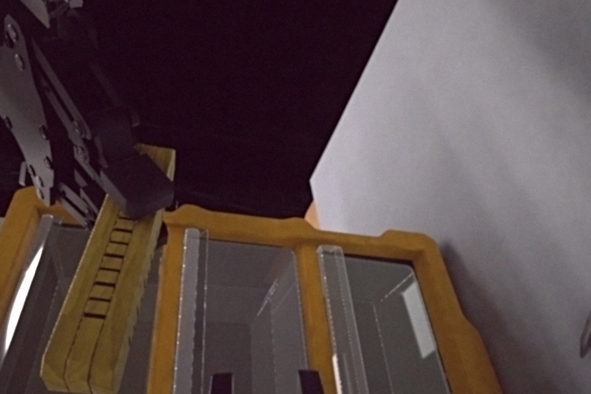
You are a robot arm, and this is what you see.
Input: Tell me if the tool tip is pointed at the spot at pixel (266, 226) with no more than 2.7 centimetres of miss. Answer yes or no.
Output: Yes.
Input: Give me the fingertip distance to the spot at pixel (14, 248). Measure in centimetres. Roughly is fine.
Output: 17 centimetres.
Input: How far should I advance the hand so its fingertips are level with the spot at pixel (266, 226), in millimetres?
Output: 146 millimetres.
